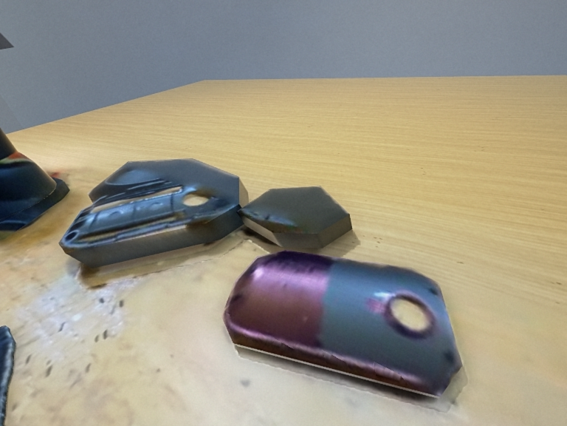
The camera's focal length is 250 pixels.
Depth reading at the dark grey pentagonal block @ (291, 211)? 3.8 inches
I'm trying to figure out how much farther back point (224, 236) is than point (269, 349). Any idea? 1.8 inches
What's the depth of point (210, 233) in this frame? 4.1 inches
